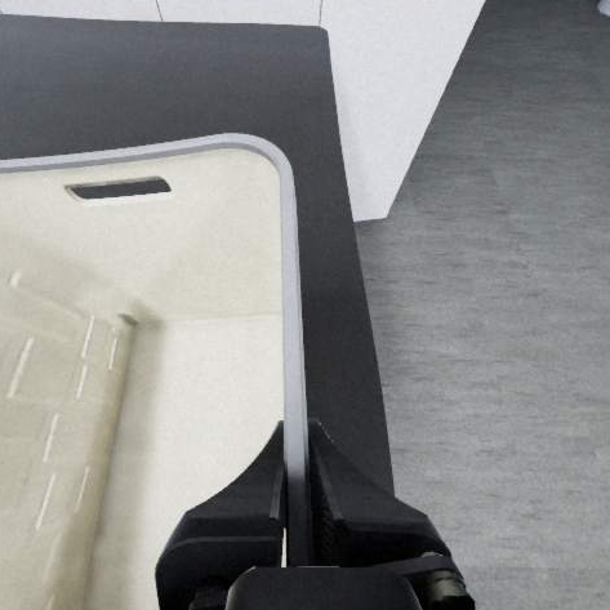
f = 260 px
How far is the spot at (352, 467) from where the picture was taken? Answer: 7.2 centimetres
Please estimate how far the spot at (188, 85) lies from the spot at (155, 103). Answer: 8.4 centimetres
how far is the spot at (452, 352) from the spot at (352, 467) in real life Answer: 125.0 centimetres
The spot at (597, 391) and the spot at (155, 103): which one is nearer to the camera? Answer: The spot at (155, 103)
So how far away from us is the spot at (382, 10) in this picture? Answer: 80.6 centimetres
